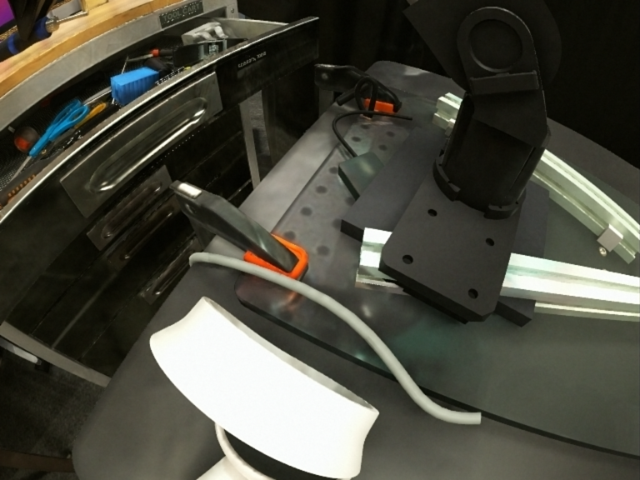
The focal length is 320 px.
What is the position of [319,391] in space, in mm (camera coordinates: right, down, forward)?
(0, 43, 83)

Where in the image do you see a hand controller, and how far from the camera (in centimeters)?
(272, 436), 7.4 centimeters

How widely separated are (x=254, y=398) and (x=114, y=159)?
0.283 metres

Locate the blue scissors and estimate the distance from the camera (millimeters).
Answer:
(59,125), 312 millimeters

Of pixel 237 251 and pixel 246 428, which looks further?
pixel 237 251

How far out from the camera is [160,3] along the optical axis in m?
0.359

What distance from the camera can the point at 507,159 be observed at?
0.149 m

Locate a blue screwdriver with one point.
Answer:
[40,32]

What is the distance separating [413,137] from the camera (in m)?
0.263

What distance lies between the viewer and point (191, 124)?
1.034ft

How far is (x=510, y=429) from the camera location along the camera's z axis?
14.6 cm

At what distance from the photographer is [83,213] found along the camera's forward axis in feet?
0.782

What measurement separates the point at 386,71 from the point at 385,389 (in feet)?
1.387

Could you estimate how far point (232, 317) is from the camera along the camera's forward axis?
148mm

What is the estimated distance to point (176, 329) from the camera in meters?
0.100

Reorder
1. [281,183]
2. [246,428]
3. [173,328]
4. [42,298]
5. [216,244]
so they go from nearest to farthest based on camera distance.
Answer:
[246,428], [173,328], [216,244], [281,183], [42,298]

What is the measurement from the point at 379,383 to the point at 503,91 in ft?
0.542

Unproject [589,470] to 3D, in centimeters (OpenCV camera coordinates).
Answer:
(18.5, 15.8, 11.7)

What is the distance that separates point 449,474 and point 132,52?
810mm

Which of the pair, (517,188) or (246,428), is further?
(517,188)
